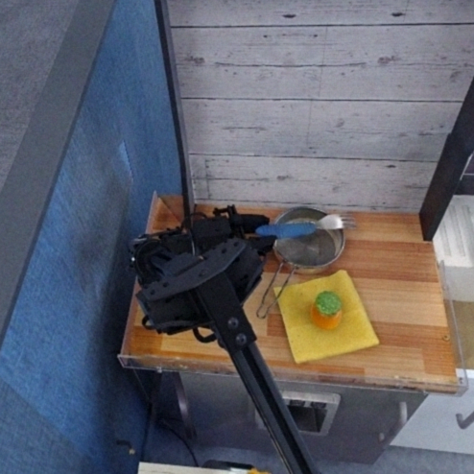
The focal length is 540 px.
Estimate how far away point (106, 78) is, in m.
0.790
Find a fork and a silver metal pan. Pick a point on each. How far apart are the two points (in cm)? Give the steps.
Fork: at (275, 228), depth ~ 73.5 cm
Silver metal pan: at (310, 248), depth ~ 77.6 cm
Gap in the image plane ~ 6.5 cm
Depth gap = 77.6 - 73.5 = 4.1 cm
Total distance = sqrt(gap in the image plane**2 + depth gap**2) = sqrt(6.5**2 + 4.1**2) = 7.7 cm
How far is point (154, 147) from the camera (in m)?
1.126
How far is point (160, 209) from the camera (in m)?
0.850
